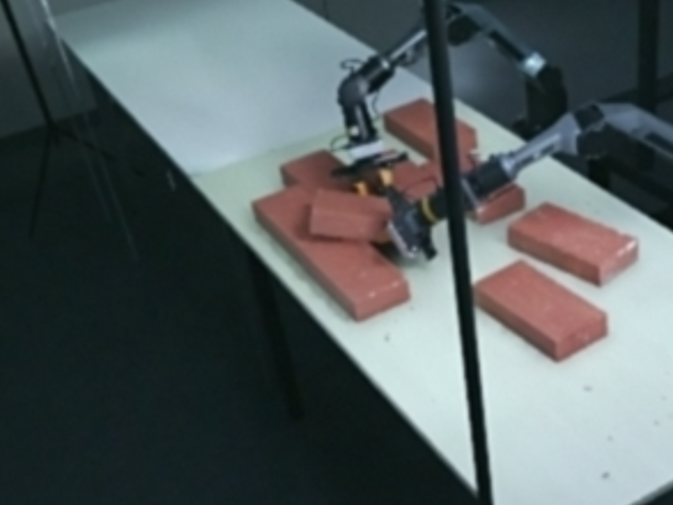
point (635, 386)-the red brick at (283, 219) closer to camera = point (635, 386)
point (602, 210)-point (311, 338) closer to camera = point (602, 210)
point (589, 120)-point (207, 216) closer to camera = point (589, 120)
